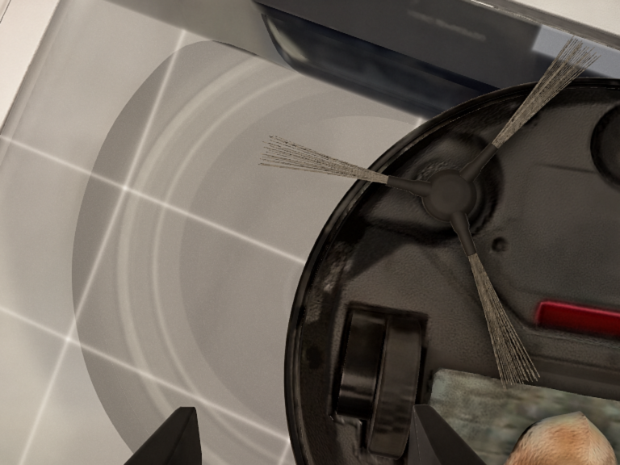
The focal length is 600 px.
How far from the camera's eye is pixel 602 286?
0.927 ft

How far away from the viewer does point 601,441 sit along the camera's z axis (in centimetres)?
25.6

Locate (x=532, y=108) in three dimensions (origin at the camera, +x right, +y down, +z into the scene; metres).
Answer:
(0.104, -0.058, 0.282)

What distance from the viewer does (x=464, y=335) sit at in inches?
11.24

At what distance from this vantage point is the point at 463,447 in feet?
0.29

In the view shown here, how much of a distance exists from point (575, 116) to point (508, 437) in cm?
15.6

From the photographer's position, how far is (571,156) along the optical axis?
291mm

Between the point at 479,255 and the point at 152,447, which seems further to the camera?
the point at 479,255

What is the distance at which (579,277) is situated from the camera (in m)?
0.28

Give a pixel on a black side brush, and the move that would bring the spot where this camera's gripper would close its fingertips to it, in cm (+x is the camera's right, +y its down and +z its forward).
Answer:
(449, 194), offset (6.7, -5.4, 17.7)

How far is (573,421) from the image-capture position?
26.3cm

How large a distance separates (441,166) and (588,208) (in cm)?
7.2

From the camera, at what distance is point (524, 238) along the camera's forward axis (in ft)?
0.94

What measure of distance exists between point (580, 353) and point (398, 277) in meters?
0.09

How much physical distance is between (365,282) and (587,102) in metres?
0.14

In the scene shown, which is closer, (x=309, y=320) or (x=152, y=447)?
(x=152, y=447)

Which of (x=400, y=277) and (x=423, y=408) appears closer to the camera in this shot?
(x=423, y=408)

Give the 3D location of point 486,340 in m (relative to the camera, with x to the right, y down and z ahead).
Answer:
(0.083, 0.051, 0.284)
